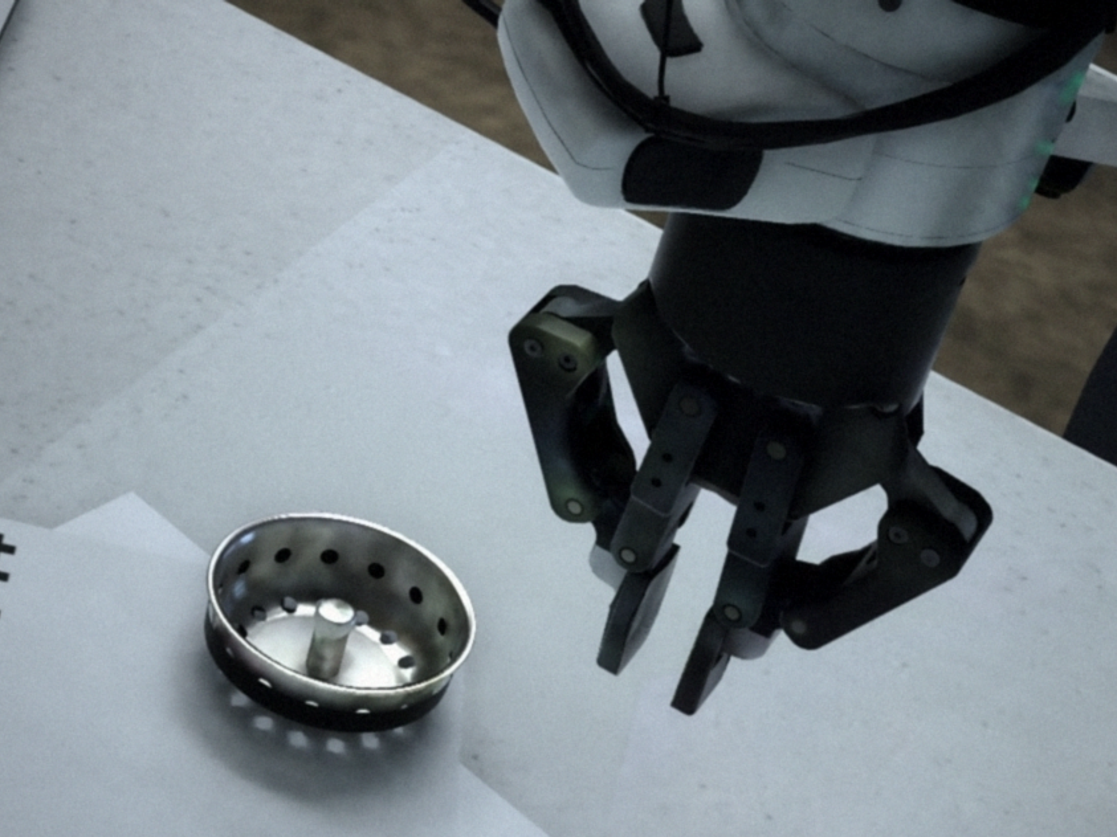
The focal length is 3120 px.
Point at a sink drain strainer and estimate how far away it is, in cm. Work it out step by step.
Position in the image: (313, 559)
Edges: (206, 585), (464, 659)
Size in the image = √((464 - 206)² + (659 - 585)²) = 268 px
True size ≈ 7.8 cm
Distance from the camera = focal length × true size / size in the image = 3120 × 7.8 / 268 = 90.8 cm
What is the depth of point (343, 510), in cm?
101.2
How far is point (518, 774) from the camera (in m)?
0.94
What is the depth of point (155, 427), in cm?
101.8
